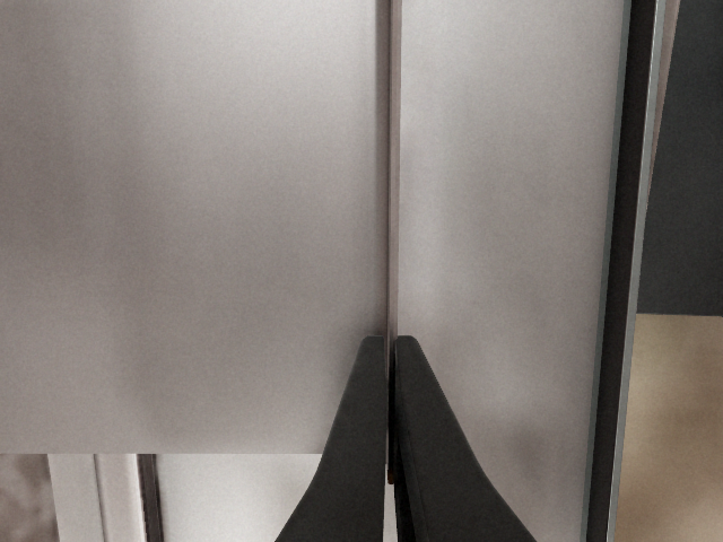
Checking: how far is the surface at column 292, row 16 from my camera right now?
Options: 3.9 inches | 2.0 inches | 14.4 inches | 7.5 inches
3.9 inches
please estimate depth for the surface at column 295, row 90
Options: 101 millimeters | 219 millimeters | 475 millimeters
101 millimeters
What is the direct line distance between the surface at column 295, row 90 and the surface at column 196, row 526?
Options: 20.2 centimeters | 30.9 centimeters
20.2 centimeters
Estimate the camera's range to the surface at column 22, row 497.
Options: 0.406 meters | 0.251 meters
0.251 meters
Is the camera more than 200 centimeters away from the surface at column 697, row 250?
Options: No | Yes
No
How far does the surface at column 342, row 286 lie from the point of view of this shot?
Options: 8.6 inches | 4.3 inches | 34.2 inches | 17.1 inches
4.3 inches
